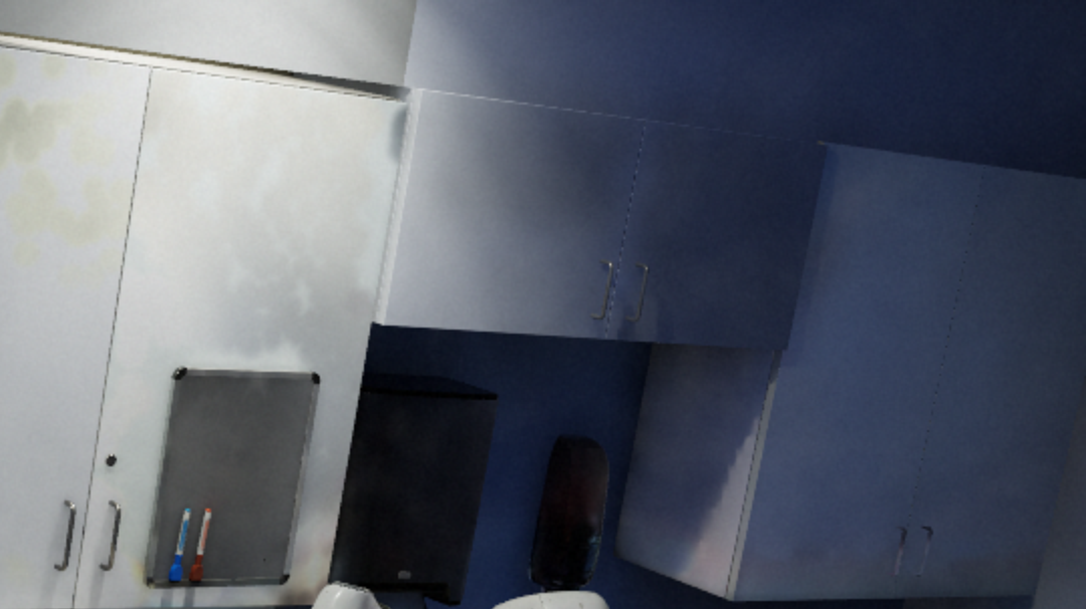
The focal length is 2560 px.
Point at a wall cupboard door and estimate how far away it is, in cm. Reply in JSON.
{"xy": [252, 404], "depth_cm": 405.3}
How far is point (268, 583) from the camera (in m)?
4.172
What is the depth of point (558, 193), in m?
4.292
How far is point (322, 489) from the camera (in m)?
4.200
